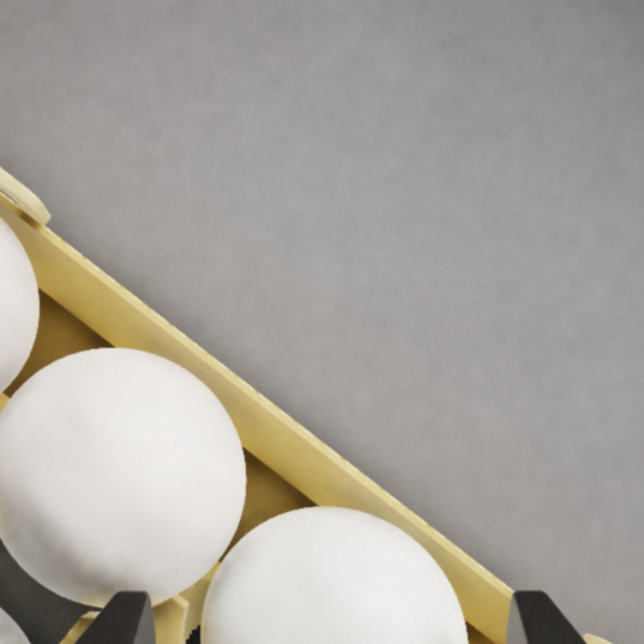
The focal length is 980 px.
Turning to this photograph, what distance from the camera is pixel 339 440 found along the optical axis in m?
0.187

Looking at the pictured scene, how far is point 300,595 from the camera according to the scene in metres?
0.132

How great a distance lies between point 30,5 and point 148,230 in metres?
0.051

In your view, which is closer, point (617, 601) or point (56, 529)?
point (56, 529)

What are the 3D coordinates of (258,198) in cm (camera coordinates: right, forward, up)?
(-1.2, 19.5, 2.4)

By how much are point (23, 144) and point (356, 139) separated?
0.065 meters

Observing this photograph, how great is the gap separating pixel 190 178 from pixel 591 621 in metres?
0.115

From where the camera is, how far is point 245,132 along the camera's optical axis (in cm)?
19.7

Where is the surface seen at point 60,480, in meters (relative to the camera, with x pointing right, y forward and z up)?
(-0.034, 0.128, -0.021)

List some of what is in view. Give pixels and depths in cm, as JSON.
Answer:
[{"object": "white egg", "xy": [347, 614], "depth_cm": 12.8}]

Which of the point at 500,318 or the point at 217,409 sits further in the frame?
the point at 500,318

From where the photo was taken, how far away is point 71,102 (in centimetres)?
19.6

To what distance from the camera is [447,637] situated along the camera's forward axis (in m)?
0.133

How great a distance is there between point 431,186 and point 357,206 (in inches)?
0.61

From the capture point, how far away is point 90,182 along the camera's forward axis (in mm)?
193

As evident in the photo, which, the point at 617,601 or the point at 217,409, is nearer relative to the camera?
the point at 217,409

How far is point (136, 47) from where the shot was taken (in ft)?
0.652

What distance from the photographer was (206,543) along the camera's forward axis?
5.38 inches
